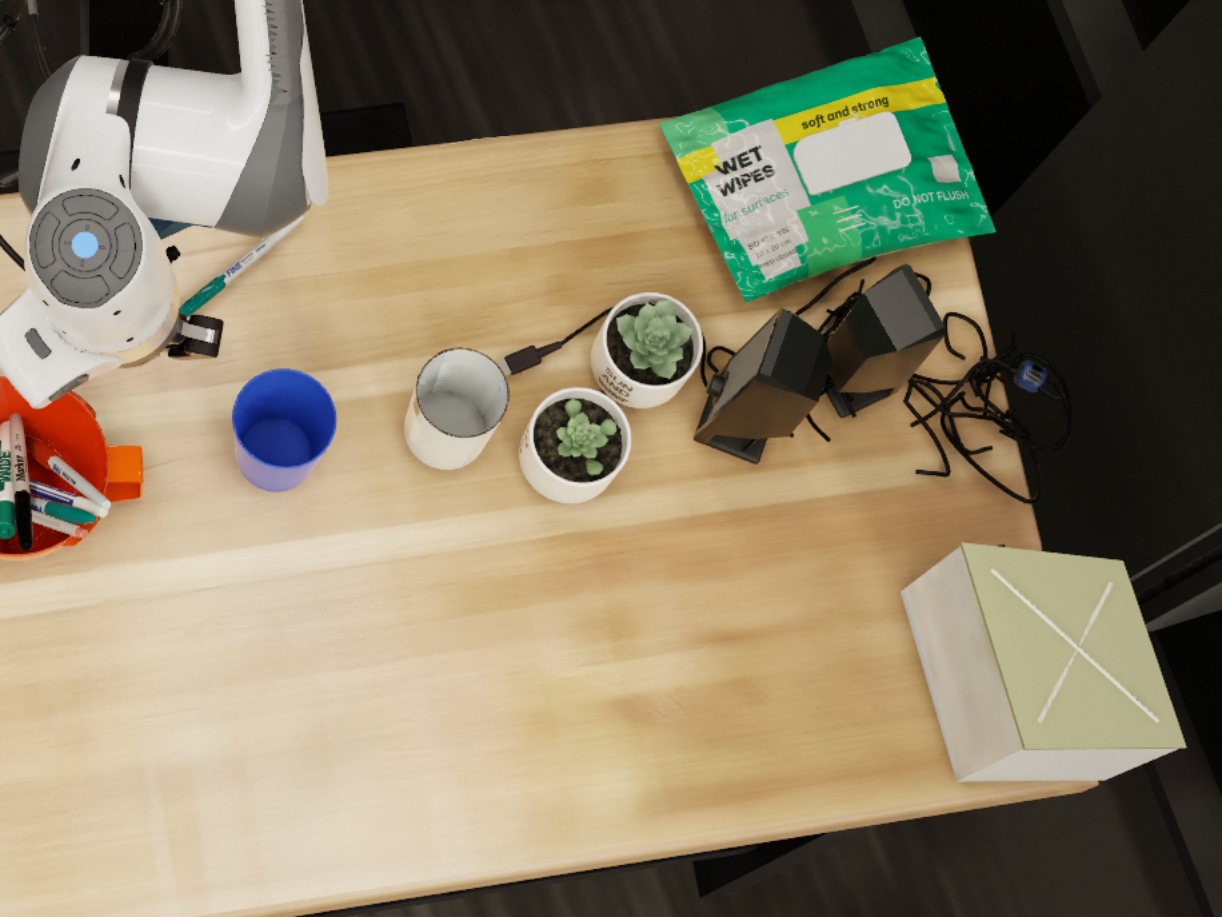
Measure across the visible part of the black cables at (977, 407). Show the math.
Real size ≈ 13.0 cm
Edges: (910, 383), (1068, 439)
Size in the image = √((1068 - 910)² + (439 - 383)²) = 168 px
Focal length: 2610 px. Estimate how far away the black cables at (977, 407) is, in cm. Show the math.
Depth = focal length · real size / size in the image = 2610 · 13.0 / 168 = 202.0 cm
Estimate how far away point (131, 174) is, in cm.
162.1
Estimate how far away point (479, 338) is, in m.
2.049
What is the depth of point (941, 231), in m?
2.081
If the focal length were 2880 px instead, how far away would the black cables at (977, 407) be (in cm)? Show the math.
Depth = focal length · real size / size in the image = 2880 · 13.0 / 168 = 222.9 cm
